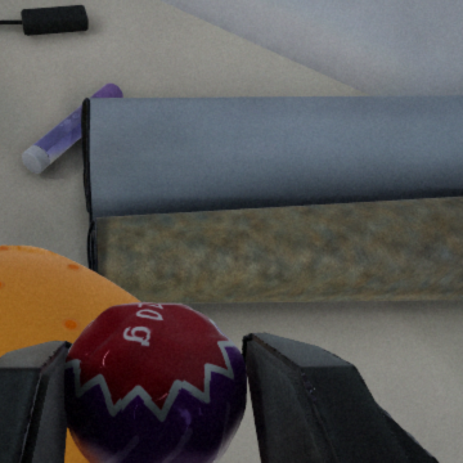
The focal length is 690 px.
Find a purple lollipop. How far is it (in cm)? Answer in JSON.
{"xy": [170, 351], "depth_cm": 9.2}
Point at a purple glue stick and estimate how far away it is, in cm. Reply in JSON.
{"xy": [58, 138], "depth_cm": 56.7}
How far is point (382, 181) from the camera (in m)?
0.517
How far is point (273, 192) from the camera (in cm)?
51.7
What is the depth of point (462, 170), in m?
0.514
